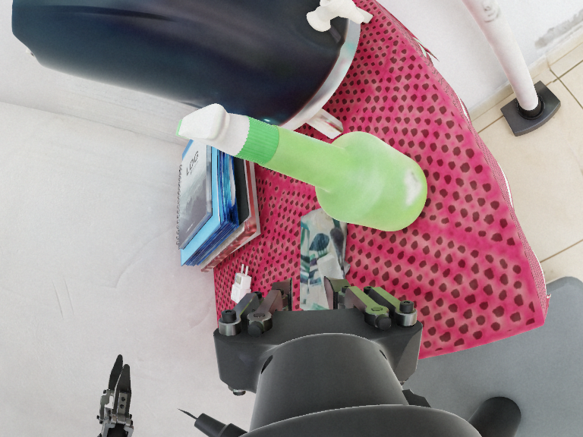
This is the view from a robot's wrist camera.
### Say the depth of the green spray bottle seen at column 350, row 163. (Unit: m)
0.221m.

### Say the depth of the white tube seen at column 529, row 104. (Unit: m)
0.625m.

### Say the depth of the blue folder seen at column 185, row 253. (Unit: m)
0.581m.

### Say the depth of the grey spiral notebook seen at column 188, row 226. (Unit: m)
0.546m.

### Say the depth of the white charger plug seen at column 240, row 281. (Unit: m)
0.491m.

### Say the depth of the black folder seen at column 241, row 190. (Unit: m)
0.497m.

